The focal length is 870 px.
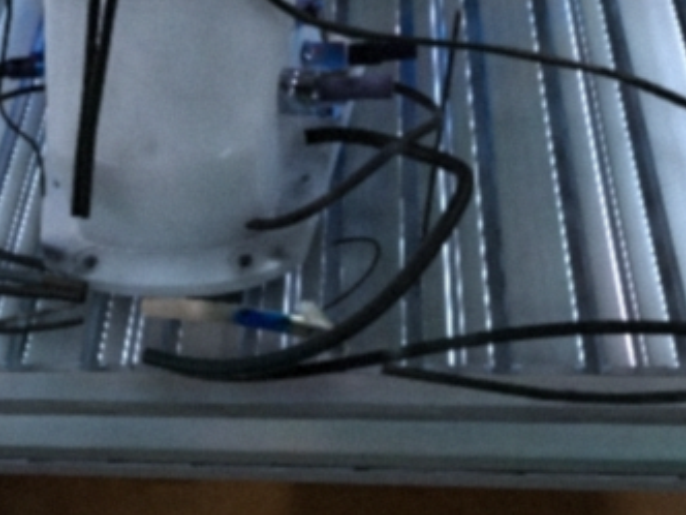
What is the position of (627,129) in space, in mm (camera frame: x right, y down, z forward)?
(154, -70, 499)

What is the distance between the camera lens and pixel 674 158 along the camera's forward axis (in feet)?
1.55

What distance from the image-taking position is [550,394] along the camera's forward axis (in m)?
0.38

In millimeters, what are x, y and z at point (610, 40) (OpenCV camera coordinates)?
(156, -129, 539)

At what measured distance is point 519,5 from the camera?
0.55 metres

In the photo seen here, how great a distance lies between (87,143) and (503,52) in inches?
8.73

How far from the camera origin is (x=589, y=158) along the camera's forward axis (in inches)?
18.79

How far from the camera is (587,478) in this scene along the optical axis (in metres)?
0.41

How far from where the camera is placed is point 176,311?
1.378 feet

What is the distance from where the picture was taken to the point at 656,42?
52.2cm

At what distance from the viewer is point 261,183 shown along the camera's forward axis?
413mm

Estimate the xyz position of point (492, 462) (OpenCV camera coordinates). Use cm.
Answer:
(6.4, 9.0, 39.4)

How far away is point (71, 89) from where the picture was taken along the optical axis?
394 millimetres
